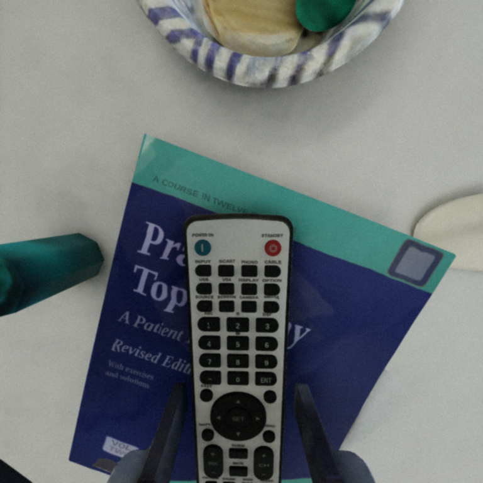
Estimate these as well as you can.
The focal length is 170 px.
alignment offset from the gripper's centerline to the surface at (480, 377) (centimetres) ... 22.7 right, 5.0 down
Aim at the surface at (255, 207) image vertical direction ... up
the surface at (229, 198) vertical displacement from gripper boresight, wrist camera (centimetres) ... 11.3 up
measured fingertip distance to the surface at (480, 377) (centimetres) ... 23.7
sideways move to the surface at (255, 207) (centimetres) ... 0.7 right
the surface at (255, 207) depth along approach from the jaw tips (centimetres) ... 0.7
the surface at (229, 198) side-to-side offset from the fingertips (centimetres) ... 0.6 left
